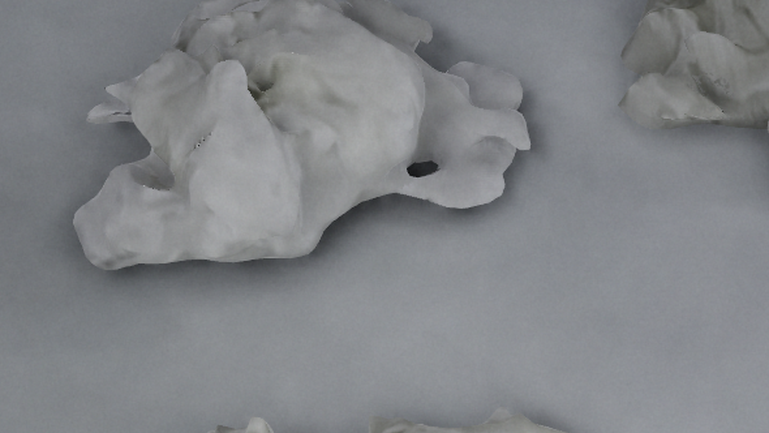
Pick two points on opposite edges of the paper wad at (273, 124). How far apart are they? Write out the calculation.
True size ≈ 6.6 cm
Edges: (142, 133), (517, 109)
Apparent size = √((517 - 142)² + (133 - 109)²) = 376 px
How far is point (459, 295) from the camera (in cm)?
60.6
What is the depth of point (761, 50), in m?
0.63
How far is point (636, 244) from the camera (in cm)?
61.2
